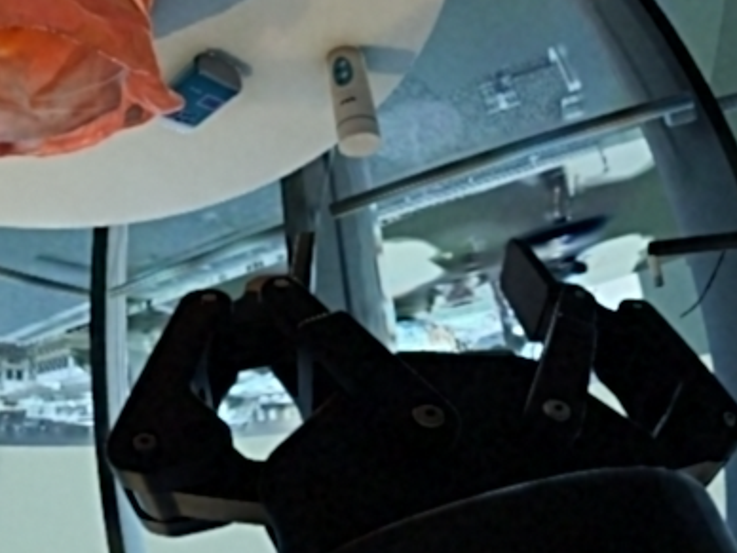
### Please report the distance between the lens and the orange plastic bag at <61, 8>. Say it as you would aloud.
One hundred seventy-one millimetres

### what is distance of the tall white cylindrical bottle at <348, 63> to the camera
Say it as you would aloud.
Four hundred nineteen millimetres

### pixel <350, 441> or pixel <310, 149> nearer to camera
Pixel <350, 441>

